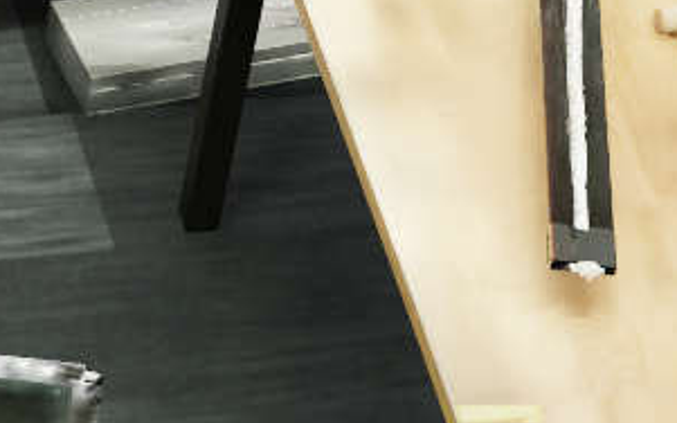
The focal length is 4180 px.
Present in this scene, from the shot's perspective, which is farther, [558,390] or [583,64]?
[583,64]

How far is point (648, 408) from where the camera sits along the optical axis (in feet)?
13.764

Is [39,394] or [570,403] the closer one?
[39,394]

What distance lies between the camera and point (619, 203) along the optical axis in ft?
14.446

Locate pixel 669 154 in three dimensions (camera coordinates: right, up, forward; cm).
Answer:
(35.4, 6.1, 447.1)

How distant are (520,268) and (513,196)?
0.106 m

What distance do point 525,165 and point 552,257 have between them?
0.200 meters

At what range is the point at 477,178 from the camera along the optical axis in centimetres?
439.6

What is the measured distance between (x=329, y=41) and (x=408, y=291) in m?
0.371

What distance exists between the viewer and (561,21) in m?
4.507

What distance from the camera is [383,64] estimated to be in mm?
4501

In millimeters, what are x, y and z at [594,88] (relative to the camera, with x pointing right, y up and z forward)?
(273, 130, 4441)

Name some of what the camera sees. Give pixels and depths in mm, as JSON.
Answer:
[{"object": "long black board", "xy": [579, 255], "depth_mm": 4256}, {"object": "white strip", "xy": [581, 169], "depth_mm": 4339}]

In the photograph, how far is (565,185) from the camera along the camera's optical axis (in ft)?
14.192

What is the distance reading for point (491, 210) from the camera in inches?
171.85

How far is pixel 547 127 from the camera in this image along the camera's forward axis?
14.388ft

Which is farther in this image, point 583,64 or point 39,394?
point 583,64
